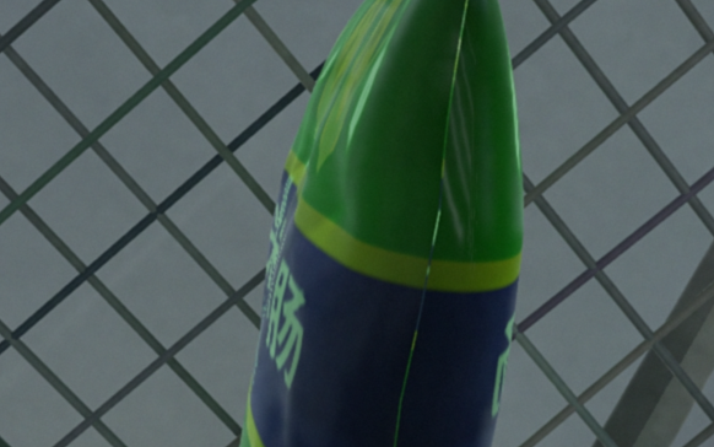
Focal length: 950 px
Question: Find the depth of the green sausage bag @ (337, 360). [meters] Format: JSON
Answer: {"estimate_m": 0.134}

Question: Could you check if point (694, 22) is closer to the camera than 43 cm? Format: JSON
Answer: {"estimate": true}

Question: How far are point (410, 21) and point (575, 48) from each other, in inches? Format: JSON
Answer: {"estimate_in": 4.5}

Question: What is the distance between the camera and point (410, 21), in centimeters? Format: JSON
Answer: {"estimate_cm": 12.7}

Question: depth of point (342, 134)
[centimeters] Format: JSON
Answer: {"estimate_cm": 14.2}

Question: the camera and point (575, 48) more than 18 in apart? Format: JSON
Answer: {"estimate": false}

